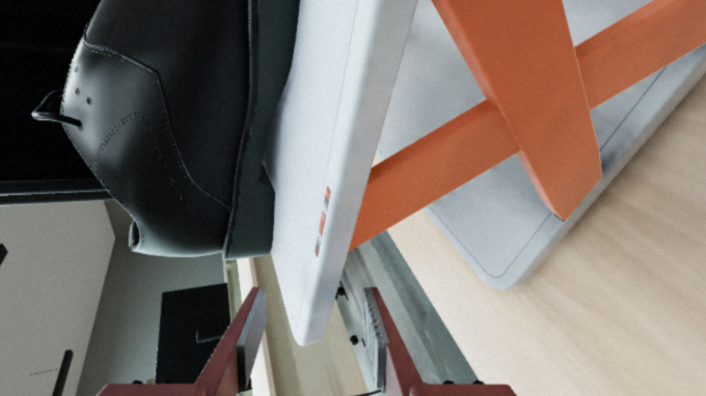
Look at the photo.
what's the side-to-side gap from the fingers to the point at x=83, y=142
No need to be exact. Maybe 0.12 metres left.
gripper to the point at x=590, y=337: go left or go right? Confirmed: right.
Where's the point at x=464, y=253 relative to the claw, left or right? Right, judging by the image.
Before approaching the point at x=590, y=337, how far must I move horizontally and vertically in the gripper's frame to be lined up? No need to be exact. You'd move 0.17 metres right and 0.04 metres down.
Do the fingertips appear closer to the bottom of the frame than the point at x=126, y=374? No.
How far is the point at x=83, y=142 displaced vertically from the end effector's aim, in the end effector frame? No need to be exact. The point at x=83, y=142 is 0.08 metres up.
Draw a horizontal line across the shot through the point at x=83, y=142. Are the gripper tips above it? No.
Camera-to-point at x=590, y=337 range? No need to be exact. Estimated at 0.19 metres.
